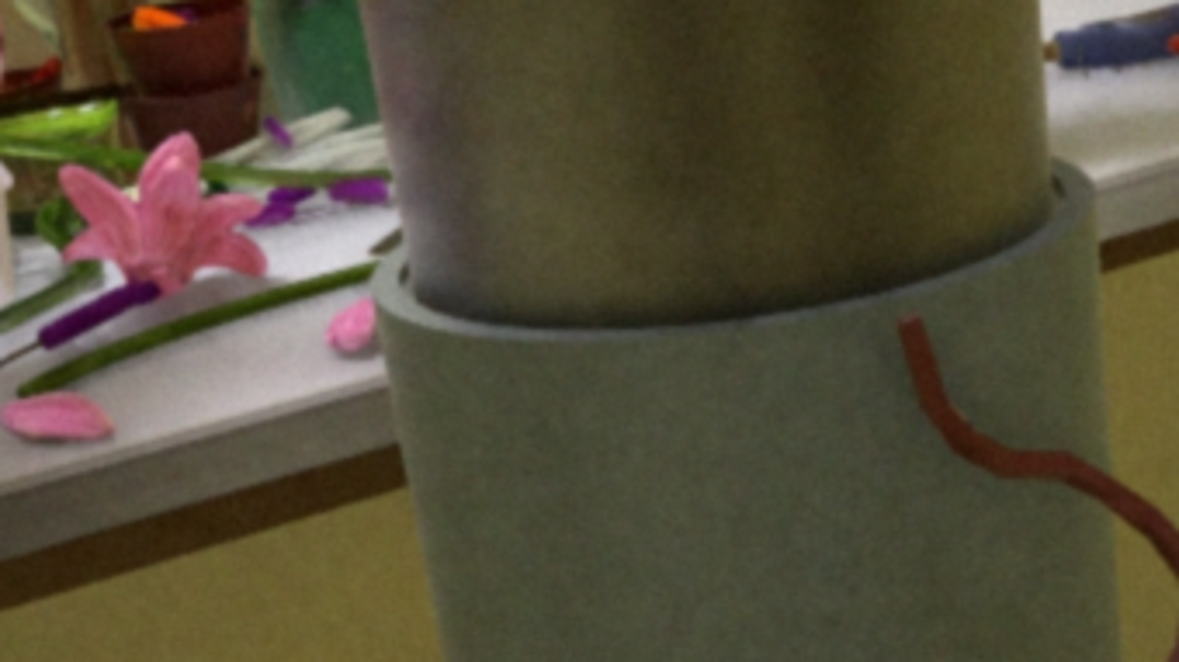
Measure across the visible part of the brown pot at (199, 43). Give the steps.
Physical size ≈ 6.4 cm
Edge pixels: (118, 57), (249, 35)
Apparent size = √((249 − 118)² + (57 − 35)²) = 133 px
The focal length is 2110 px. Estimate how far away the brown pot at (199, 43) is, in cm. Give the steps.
Depth = focal length × physical size ÷ apparent size = 2110 × 6.4 ÷ 133 = 101.5 cm
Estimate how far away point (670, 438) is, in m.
0.45
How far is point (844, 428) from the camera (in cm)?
44.4
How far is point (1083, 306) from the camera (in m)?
0.48
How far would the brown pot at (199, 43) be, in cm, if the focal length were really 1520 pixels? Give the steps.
Depth = focal length × physical size ÷ apparent size = 1520 × 6.4 ÷ 133 = 73.1 cm
